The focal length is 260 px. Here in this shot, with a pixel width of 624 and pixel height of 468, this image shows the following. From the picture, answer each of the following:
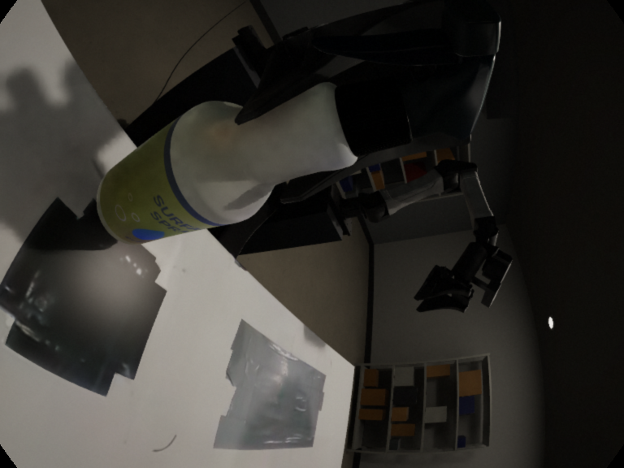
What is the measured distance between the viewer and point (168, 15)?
101.5cm

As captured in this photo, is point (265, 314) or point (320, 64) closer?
point (320, 64)

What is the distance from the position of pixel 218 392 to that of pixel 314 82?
0.341 m

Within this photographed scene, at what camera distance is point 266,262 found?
5.738 ft

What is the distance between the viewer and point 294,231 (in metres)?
0.840

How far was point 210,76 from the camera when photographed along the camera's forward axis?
45.9cm

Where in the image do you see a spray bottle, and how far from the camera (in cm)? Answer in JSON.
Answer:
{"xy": [240, 162], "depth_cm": 10.9}

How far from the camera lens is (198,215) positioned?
0.393 feet

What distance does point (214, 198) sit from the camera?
0.112m

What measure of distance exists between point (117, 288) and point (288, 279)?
71.59 inches

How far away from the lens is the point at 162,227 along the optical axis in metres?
0.135

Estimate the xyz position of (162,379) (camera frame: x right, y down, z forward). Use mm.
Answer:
(-155, 151, 210)

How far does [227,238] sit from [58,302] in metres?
0.504

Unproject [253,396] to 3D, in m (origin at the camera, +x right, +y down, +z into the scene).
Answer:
(-0.087, 0.244, 0.330)

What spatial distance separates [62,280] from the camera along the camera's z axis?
0.139 meters

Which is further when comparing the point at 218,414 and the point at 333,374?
the point at 333,374

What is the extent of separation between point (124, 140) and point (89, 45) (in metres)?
1.137

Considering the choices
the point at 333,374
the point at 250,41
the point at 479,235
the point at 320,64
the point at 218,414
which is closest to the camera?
the point at 320,64
